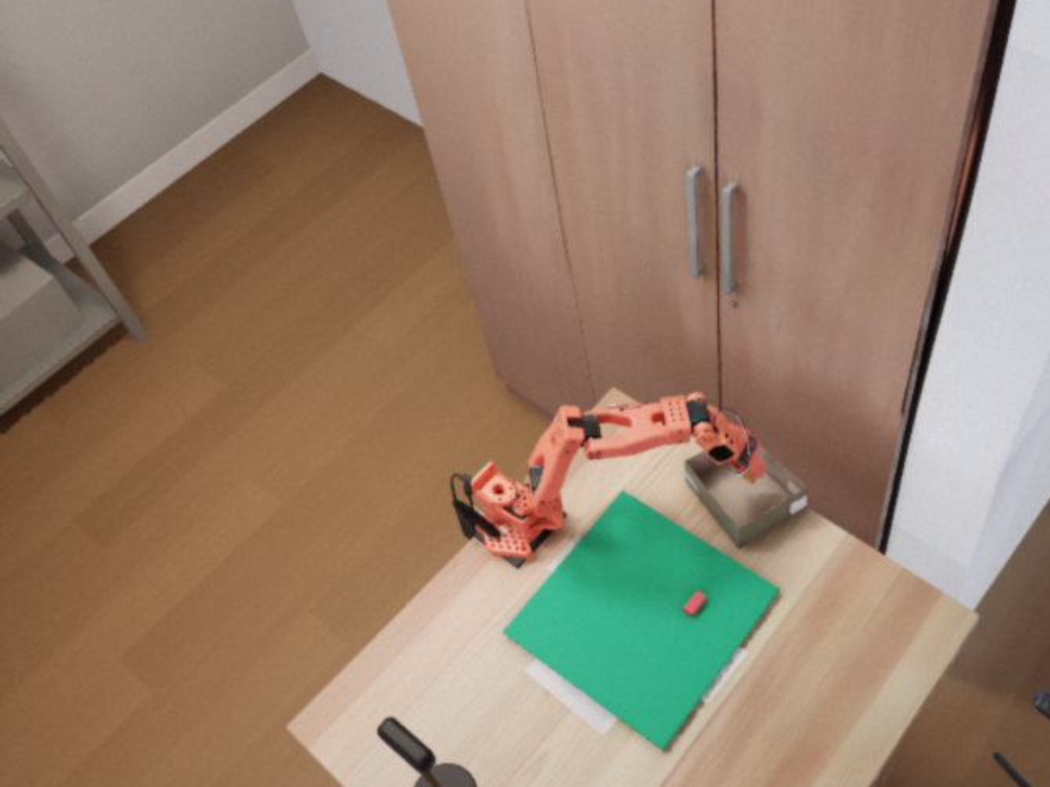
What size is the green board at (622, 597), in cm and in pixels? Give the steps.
True size ≈ 25.3 cm
Opposite edges: (566, 556), (722, 670)
Apparent size = sqrt((722 - 566)^2 + (670 - 556)^2) = 193 px
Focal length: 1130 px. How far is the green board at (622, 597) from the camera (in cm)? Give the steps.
Depth = focal length * true size / apparent size = 1130 * 25.3 / 193 = 148.1 cm
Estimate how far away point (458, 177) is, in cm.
198.2
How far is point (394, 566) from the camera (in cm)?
236.2
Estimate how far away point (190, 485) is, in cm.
253.2
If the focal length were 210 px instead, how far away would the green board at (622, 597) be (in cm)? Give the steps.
Depth = focal length * true size / apparent size = 210 * 25.3 / 193 = 27.5 cm
